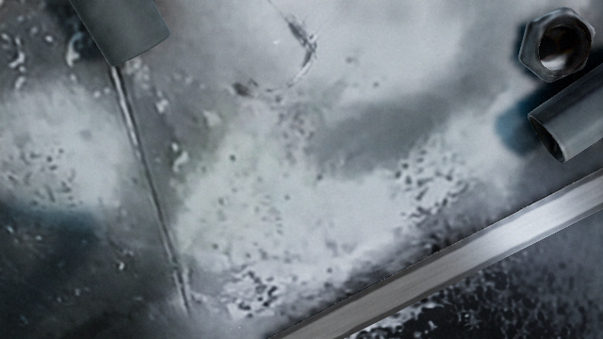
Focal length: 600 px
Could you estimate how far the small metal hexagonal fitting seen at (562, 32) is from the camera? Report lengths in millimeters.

About 213 mm.

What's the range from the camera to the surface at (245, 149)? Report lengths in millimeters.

About 224 mm.

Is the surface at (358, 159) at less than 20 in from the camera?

Yes.

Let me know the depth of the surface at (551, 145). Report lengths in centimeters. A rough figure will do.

About 23 cm.

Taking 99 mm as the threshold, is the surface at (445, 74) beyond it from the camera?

Yes.

